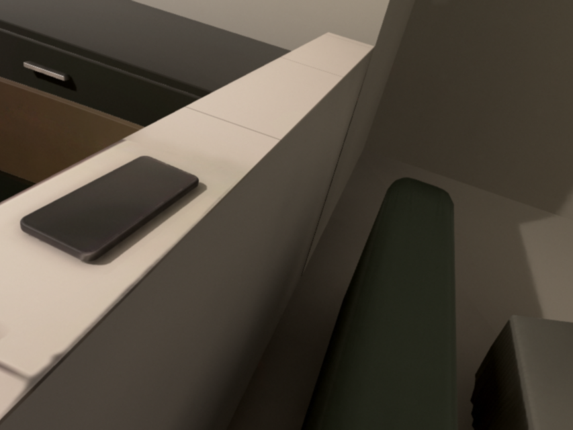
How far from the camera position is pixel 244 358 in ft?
3.739

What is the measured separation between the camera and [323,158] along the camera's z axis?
3.993 ft

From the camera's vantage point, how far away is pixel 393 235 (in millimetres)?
1177

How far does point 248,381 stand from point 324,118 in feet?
2.968

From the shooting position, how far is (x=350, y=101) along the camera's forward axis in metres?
1.349

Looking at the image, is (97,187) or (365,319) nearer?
(97,187)

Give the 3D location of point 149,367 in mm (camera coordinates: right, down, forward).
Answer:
(-140, 156, 451)

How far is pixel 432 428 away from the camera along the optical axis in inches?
27.80

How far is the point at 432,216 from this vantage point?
4.293 ft

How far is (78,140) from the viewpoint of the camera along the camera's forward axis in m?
0.742

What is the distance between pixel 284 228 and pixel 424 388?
43.0 cm

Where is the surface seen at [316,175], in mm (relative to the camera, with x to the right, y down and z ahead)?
(83, -109, 1203)

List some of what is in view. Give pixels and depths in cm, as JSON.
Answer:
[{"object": "black smartphone", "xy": [103, 226], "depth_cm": 38.0}]

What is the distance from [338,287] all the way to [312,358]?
1.440 ft

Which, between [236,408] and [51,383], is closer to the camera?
[51,383]

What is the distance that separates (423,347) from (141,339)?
618 mm

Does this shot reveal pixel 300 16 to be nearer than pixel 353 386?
No

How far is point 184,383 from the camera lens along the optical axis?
24.23 inches
